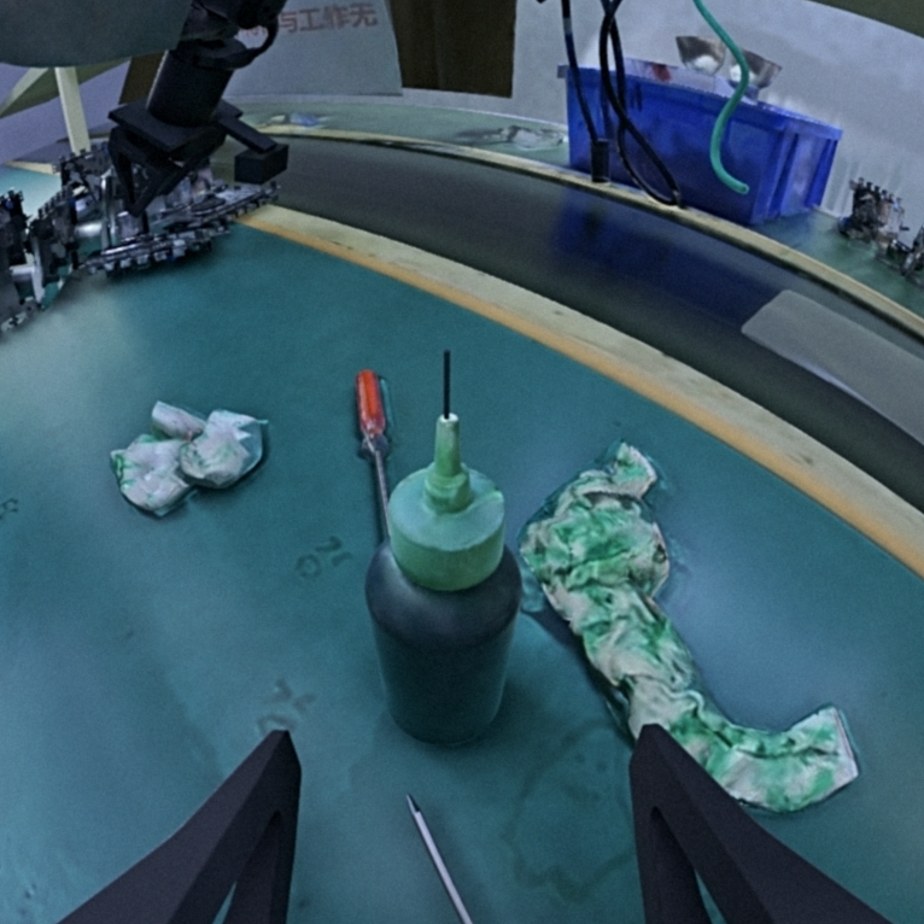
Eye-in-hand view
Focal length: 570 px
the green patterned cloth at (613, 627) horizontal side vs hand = Right
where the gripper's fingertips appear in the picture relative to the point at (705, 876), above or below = Above
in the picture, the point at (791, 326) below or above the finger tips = Above
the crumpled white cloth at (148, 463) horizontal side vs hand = Left
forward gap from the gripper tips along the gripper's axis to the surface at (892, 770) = 17 millimeters
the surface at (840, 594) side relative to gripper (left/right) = Right
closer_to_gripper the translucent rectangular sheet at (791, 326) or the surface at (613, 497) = The surface at (613, 497)
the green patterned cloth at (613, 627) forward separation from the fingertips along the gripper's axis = 66 millimeters
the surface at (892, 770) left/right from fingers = Right by 149 millimeters
